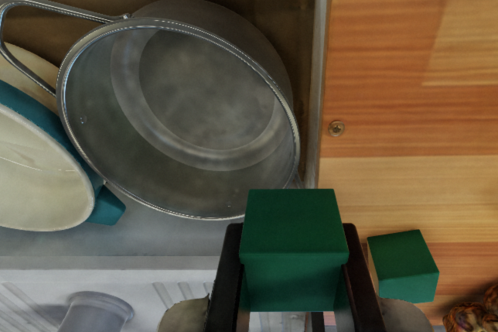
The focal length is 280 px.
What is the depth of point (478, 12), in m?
0.09
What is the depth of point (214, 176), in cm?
23.1
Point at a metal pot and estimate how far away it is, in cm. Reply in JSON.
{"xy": [209, 141], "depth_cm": 22.7}
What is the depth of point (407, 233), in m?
0.16
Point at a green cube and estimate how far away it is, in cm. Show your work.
Location: (405, 260)
Edges: (371, 273), (435, 263)
Size in pixels = sqrt((435 - 371)^2 + (273 - 263)^2) = 65 px
Actual size: about 3.5 cm
Depth = focal length * actual size / size in pixels = 280 * 3.5 / 65 = 15.1 cm
